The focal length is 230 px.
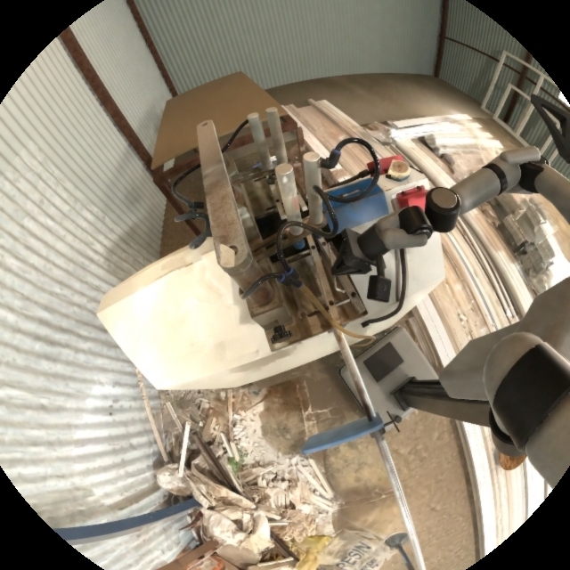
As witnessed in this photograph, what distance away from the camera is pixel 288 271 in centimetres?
35.0

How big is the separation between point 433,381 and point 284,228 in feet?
2.86

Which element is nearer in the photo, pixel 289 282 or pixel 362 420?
pixel 289 282

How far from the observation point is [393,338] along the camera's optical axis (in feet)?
4.00

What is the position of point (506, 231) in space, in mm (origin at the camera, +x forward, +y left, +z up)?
(1257, -1820, 443)

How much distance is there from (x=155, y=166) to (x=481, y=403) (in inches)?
72.96

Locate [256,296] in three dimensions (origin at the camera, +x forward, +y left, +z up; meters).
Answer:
(0.377, 0.046, -0.018)

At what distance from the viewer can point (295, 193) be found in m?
0.35

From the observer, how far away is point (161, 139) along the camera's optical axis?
1337 mm

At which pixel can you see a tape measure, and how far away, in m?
[401,174], 0.534 m

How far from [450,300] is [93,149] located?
9.341 feet

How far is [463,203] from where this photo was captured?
0.968ft

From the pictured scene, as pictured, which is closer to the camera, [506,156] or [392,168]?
[506,156]

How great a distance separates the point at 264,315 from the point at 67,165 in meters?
1.65

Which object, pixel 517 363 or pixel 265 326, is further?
pixel 265 326

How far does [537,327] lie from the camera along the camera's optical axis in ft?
0.61

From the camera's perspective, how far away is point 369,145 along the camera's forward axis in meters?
0.29

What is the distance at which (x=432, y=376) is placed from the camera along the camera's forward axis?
1088mm
